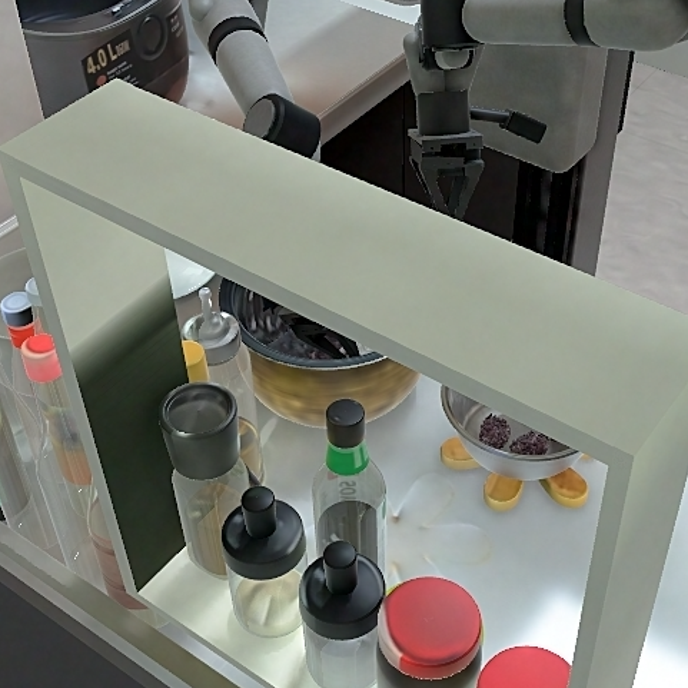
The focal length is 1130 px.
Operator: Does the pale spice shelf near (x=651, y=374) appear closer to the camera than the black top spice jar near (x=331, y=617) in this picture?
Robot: yep
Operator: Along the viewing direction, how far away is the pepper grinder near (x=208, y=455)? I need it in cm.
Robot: about 82.4 centimeters
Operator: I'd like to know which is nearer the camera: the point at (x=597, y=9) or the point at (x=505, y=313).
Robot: the point at (x=505, y=313)
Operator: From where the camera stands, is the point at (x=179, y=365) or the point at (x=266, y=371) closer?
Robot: the point at (x=179, y=365)
